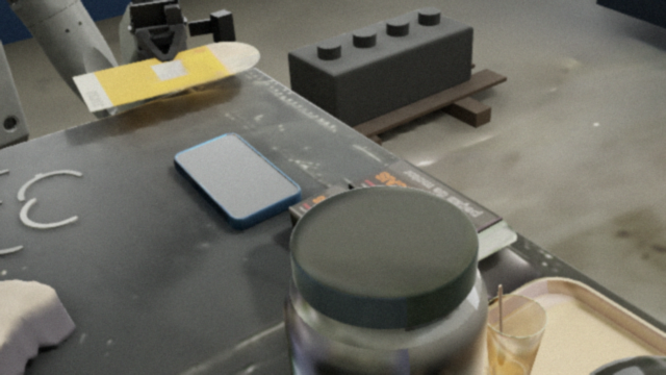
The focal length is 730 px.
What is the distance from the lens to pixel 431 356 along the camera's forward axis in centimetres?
33.0

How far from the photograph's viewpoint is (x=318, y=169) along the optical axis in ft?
2.561

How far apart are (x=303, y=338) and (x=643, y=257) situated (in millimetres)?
2243

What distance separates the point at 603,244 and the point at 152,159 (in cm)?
193.7

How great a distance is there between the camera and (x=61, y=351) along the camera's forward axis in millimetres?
578

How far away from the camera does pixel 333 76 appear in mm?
2820

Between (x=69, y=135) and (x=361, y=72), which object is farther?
(x=361, y=72)

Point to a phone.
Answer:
(257, 181)

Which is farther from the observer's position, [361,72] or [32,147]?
[361,72]

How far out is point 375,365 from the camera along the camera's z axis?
32.8cm

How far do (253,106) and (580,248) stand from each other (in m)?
1.768

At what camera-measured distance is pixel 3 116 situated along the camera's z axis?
133.0 cm

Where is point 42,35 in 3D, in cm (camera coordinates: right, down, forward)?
(-55.6, -28.9, 140.2)

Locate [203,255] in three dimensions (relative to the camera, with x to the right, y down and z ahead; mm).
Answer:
(-119, 63, 674)

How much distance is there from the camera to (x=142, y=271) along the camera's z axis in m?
0.660

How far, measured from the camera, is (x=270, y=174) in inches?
29.73

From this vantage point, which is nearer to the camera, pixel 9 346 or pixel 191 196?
pixel 9 346

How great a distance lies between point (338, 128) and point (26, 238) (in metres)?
0.356
